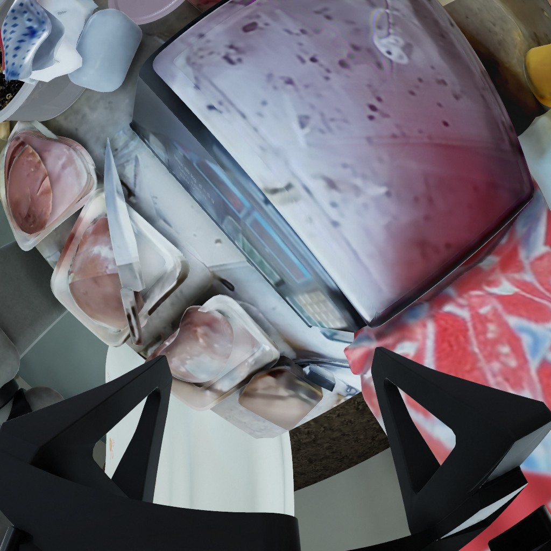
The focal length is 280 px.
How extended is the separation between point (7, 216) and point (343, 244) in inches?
17.78

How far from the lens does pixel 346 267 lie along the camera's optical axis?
0.708 feet

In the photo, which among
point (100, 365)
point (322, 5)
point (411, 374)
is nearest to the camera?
point (411, 374)

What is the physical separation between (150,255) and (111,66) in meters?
0.228

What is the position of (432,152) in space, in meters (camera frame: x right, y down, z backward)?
(0.123, -0.097, -0.179)

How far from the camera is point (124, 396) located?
0.072m

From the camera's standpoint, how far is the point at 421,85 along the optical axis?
0.519 ft

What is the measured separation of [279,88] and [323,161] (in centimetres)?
6.2

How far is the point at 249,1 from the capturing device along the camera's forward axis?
132mm

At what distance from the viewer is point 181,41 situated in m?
0.142

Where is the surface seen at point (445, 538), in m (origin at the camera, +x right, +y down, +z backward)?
(0.052, 0.080, -0.046)

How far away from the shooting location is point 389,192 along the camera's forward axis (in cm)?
19.3

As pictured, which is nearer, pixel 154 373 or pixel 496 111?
pixel 154 373

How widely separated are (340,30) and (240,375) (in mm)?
413

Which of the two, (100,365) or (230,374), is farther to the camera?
(100,365)

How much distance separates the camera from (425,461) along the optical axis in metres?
0.076

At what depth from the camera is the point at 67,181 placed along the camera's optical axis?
9.79 inches
